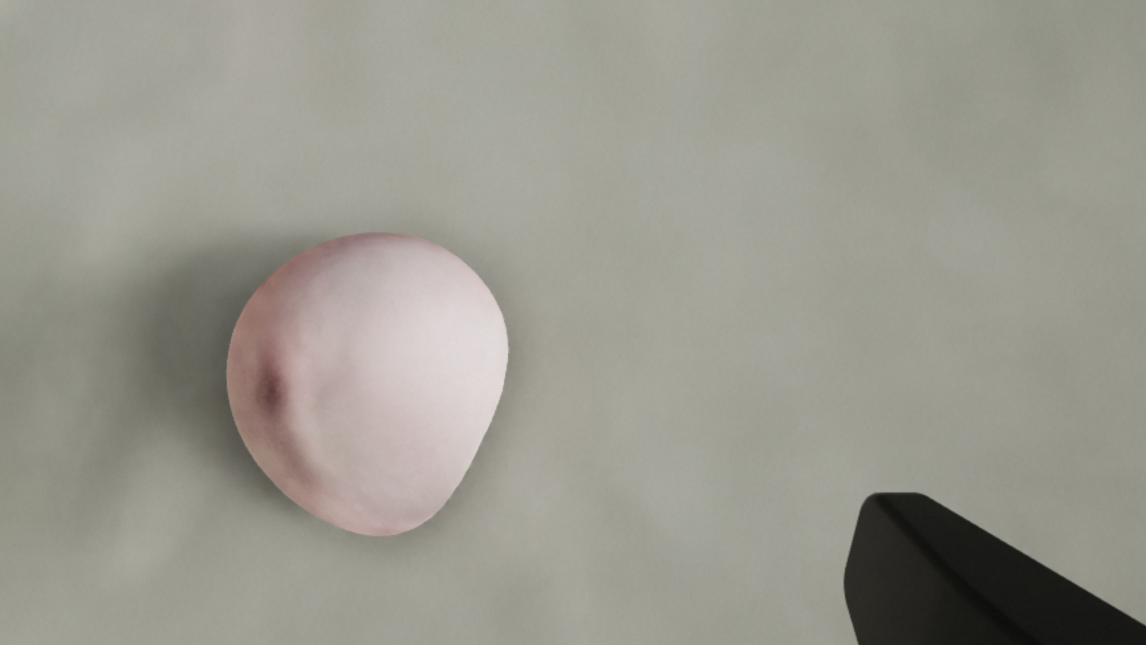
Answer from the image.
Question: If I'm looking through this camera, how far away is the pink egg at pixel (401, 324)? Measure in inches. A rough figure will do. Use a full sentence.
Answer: In this image, the depth of the pink egg at pixel (401, 324) is roughly 9 inches.

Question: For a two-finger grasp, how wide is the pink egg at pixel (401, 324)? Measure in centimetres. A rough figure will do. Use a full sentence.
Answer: The pink egg at pixel (401, 324) measures 6 centimetres across.

